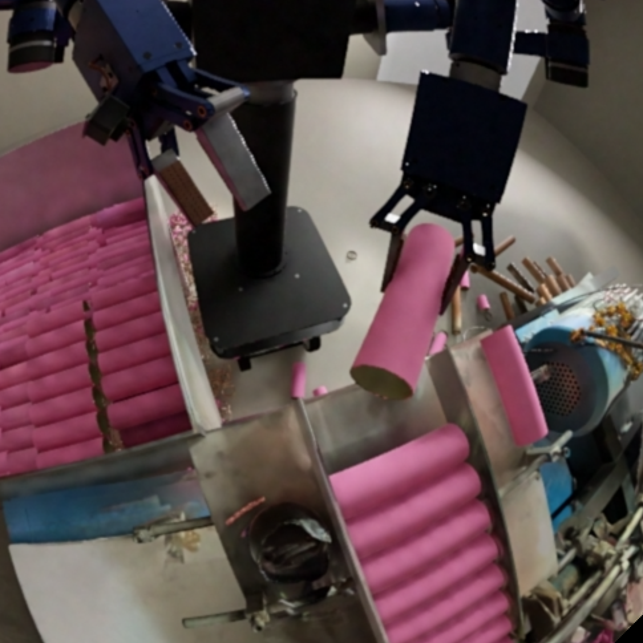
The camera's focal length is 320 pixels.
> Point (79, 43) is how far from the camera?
114 millimetres
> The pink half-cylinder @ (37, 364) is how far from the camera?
496 millimetres
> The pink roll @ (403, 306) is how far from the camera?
249 millimetres
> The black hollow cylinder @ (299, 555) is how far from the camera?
298 millimetres
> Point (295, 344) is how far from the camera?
1353 millimetres
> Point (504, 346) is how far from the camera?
401 millimetres
